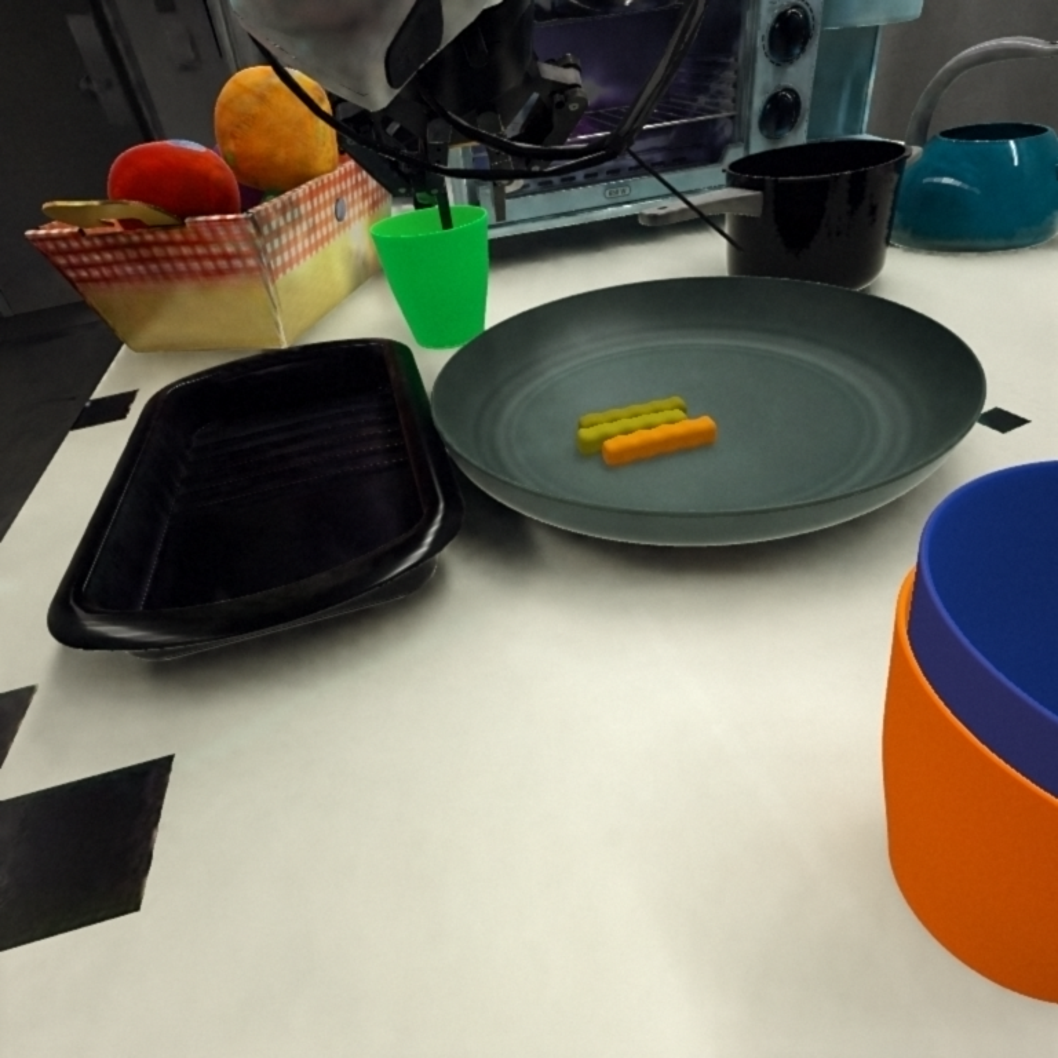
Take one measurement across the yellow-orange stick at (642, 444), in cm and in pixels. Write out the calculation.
True size ≈ 5.4 cm
Edge pixels: (603, 454), (716, 427)
Size in the image = sqrt((716 - 603)^2 + (454 - 427)^2) = 116 px
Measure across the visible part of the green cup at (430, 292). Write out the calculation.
True size ≈ 10.1 cm
Edge pixels: (428, 208), (432, 348)
Size in the image = sqrt((432 - 428)^2 + (348 - 208)^2) = 140 px
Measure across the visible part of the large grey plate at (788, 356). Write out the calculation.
True size ≈ 24.0 cm
Edge pixels: (431, 410), (982, 410)
Size in the image = 982 - 431 = 551 px
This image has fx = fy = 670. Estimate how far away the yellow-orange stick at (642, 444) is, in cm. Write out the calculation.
Distance = focal length * true size / size in the image = 670 * 5.4 / 116 = 31.2 cm
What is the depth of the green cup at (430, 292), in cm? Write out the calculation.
Distance = focal length * true size / size in the image = 670 * 10.1 / 140 = 48.3 cm
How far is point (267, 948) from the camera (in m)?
0.17
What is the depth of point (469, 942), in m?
0.16
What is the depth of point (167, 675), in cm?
24.6
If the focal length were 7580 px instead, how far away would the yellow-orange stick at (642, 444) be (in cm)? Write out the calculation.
Distance = focal length * true size / size in the image = 7580 * 5.4 / 116 = 352.9 cm
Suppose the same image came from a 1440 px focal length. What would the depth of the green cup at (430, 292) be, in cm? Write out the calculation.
Distance = focal length * true size / size in the image = 1440 * 10.1 / 140 = 103.9 cm
